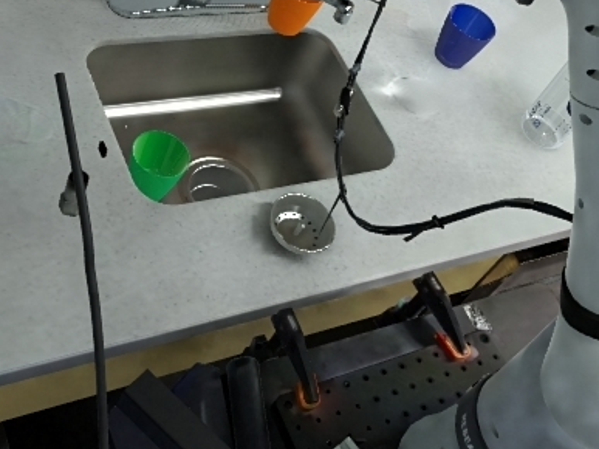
Input: In this image, is the blue cup at <466, 27> narrower than 3 centimetres? Return a boolean.
Output: False
Input: I'd like to know which is nearer the camera: the faucet at <203, 2> or the black cylinder at <254, 428>.
Output: The black cylinder
Input: How long is it, the blue cup at <466, 27>, in centimeters? Don't use digits.
Output: Ten centimetres
Input: I want the one farther from the camera, the sink strainer at <291, 214> or the blue cup at <466, 27>.
Output: The blue cup
